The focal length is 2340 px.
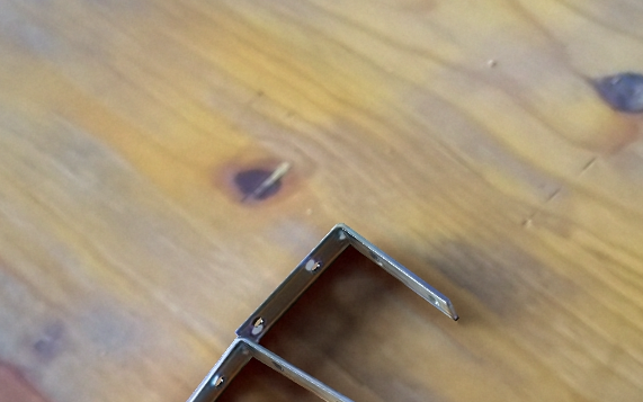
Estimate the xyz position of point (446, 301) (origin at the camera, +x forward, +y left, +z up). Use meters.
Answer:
(0.888, -0.047, -0.038)

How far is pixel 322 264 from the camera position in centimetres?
92.5

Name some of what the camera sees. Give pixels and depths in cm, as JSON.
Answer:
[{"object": "angle bracket", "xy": [224, 368], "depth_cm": 90.7}]

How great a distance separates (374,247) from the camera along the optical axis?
91.1 centimetres

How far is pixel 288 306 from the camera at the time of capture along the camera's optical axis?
3.029ft

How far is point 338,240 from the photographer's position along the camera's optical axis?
3.032 ft

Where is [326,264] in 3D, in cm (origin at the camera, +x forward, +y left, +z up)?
(92.7, -0.2, -2.5)

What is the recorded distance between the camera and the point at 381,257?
909 mm

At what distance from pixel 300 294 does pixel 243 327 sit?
0.096 ft

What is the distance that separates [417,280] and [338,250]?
0.146ft

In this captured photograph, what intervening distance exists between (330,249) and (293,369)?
0.057 m

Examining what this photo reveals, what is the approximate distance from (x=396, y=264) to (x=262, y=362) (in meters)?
0.066

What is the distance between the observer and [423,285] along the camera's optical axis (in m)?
0.895

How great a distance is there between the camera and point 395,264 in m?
0.904

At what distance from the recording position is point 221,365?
0.904m
